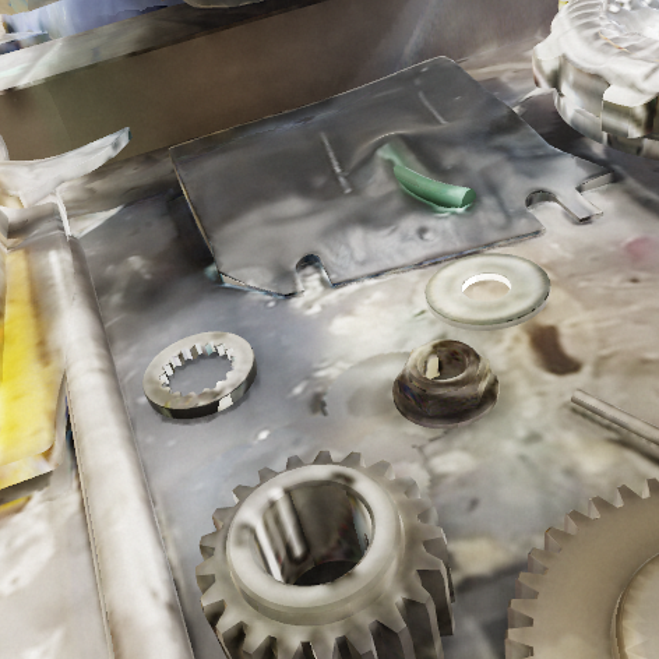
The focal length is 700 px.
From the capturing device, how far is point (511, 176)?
0.20m

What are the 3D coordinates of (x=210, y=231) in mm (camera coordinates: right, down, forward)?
(-36, -29, 210)

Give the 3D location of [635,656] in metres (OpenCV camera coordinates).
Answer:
(0.038, 0.040, 0.087)

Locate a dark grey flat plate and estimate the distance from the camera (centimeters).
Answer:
[346,225], 20.1 centimeters

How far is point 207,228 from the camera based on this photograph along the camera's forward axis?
0.21 m

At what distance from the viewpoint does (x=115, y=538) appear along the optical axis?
0.12 metres

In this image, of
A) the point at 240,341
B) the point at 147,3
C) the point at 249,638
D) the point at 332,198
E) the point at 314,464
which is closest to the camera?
the point at 249,638

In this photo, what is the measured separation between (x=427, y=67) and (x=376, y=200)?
8.7 centimetres

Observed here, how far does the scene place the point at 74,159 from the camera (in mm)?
219

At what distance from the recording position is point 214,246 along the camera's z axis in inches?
8.08

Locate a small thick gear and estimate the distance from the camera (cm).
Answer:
(376, 608), 9.4 cm

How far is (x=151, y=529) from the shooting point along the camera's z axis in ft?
0.40

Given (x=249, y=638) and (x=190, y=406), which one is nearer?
(x=249, y=638)

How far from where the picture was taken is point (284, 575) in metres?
0.12

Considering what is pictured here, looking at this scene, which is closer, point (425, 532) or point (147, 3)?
point (425, 532)

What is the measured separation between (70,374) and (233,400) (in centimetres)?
3.9

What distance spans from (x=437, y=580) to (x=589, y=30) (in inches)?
6.52

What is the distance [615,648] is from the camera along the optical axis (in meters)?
0.09

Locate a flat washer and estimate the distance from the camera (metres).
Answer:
(500,314), 0.164 metres

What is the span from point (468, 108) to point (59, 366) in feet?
0.51

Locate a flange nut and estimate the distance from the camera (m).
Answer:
(434, 404), 0.141 m
